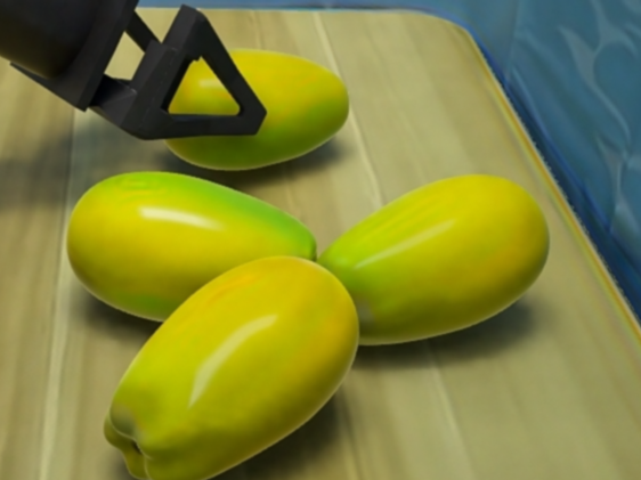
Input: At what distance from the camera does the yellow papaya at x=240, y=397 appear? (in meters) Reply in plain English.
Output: The yellow papaya at x=240, y=397 sits 0.450 meters from the camera.
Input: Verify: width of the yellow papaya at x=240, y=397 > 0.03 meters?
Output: Yes.
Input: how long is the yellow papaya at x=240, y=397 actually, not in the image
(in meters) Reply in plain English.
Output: The overall length of the yellow papaya at x=240, y=397 works out to 0.108 meters.
